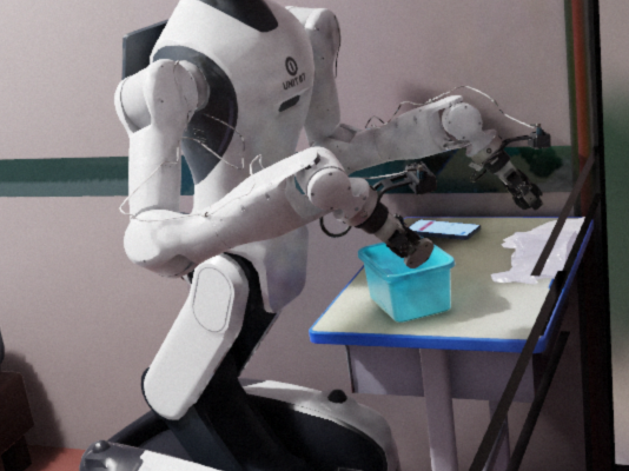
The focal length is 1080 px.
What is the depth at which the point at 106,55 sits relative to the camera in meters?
2.760

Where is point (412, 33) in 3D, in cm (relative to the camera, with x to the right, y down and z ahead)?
(22.3, -45.8, 245.3)

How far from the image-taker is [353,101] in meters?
2.565

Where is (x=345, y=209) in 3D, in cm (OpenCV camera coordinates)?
(5.2, -4.4, 177.9)

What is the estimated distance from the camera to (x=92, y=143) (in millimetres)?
2874

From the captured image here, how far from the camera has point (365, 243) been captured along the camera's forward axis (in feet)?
8.835

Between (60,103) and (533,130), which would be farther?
(60,103)

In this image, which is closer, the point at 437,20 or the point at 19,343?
the point at 437,20

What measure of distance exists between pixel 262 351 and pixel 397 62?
0.900 meters

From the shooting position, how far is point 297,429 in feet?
8.598

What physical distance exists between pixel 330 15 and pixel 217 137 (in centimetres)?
41.1

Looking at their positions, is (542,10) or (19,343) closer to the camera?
(542,10)

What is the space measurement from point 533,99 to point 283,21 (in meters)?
0.627

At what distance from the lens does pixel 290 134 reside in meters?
2.189

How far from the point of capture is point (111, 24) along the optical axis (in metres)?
2.722

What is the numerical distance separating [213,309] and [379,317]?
1.334 feet

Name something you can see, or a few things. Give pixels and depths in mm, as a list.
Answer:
- smartphone (429, 230): 2476 mm

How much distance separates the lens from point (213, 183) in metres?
2.171
